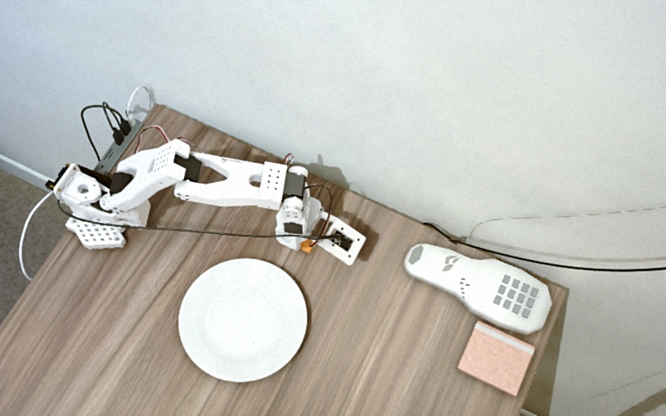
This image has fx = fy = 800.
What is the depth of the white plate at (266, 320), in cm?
108.1
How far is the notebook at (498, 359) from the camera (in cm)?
104.6
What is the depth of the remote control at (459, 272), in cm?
110.0
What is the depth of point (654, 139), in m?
0.80
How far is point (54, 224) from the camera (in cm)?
195.8
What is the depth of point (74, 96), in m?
1.42
